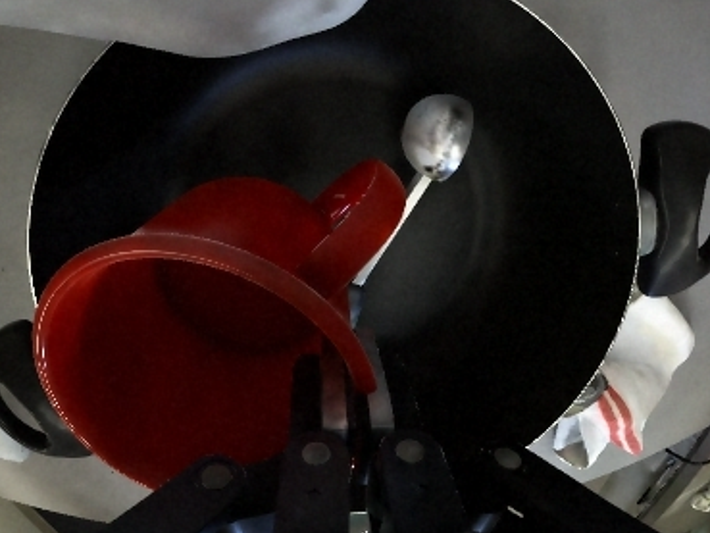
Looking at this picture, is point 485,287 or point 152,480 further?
point 485,287

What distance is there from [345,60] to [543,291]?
0.16m

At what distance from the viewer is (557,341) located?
0.616 feet

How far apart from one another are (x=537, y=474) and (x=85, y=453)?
206 mm

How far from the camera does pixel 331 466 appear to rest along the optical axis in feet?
0.21

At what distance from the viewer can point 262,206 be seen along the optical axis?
10.8cm

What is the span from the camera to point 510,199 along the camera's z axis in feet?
0.71

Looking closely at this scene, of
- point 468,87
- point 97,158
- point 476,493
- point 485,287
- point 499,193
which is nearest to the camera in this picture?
point 476,493

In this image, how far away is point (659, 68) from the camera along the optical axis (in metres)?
0.20

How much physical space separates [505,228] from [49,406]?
266mm

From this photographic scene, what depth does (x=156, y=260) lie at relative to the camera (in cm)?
14.7

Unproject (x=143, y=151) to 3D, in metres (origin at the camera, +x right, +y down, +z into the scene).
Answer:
(-0.106, -0.060, 0.173)

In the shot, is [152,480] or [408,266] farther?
[408,266]

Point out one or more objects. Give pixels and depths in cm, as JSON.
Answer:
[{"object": "red mug", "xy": [214, 329], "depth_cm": 16.6}]

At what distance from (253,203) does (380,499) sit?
3.27 inches

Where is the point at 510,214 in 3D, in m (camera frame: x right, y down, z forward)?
(0.093, -0.031, 0.221)

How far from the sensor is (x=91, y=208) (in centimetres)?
14.7

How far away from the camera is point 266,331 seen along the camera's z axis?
0.549ft
